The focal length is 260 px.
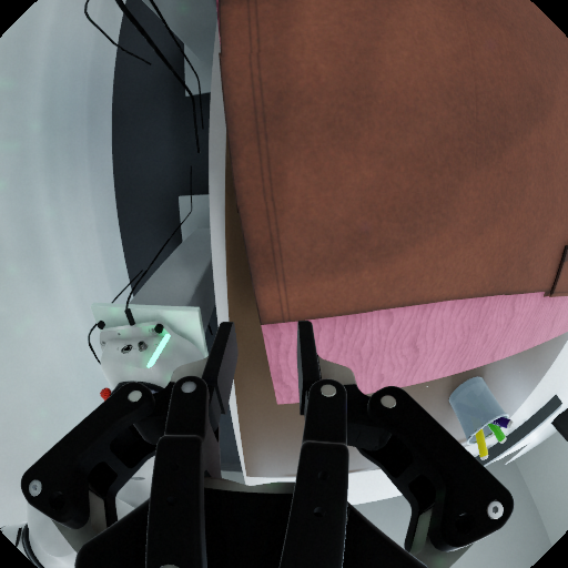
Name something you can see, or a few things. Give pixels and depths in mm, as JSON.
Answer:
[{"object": "light blue pen cup", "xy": [470, 411], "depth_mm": 330}]

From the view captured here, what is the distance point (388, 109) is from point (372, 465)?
728 millimetres

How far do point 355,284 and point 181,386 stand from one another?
0.360 feet

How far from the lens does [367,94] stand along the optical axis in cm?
9.7

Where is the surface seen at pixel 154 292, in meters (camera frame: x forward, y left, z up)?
(0.520, 0.283, -0.018)

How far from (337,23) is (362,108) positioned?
1.92 inches

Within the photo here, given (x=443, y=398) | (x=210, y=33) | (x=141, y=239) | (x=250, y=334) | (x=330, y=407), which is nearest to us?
(x=330, y=407)

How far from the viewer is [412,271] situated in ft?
0.472

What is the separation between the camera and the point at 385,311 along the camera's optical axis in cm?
16.3

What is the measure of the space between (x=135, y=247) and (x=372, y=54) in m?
1.132

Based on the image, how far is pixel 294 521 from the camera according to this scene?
3.6 centimetres

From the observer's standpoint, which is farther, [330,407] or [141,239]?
[141,239]

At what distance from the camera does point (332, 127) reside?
4.18 inches

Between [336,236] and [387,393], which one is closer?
[387,393]

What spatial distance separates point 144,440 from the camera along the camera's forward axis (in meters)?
0.074

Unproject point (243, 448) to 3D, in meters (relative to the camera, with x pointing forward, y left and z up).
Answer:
(0.451, 0.083, -0.336)

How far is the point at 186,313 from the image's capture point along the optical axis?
407mm

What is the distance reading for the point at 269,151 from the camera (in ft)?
0.367
